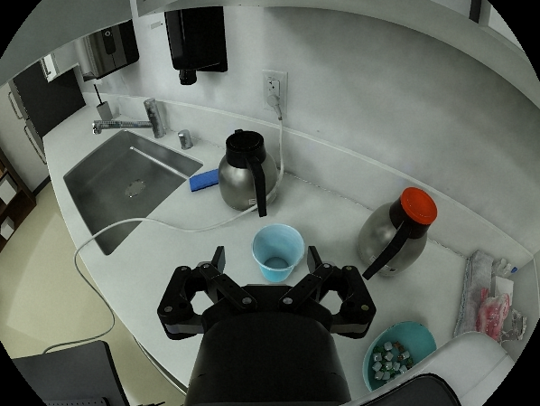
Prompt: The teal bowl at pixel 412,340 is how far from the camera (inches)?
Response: roughly 11.9 inches

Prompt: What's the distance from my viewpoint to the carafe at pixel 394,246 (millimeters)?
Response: roughly 306 millimeters

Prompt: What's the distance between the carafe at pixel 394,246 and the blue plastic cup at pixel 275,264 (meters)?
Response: roughly 0.255 meters

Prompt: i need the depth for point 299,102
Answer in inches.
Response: roughly 18.5 inches

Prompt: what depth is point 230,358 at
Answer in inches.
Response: roughly 2.4 inches

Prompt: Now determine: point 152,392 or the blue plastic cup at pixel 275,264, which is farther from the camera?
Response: point 152,392

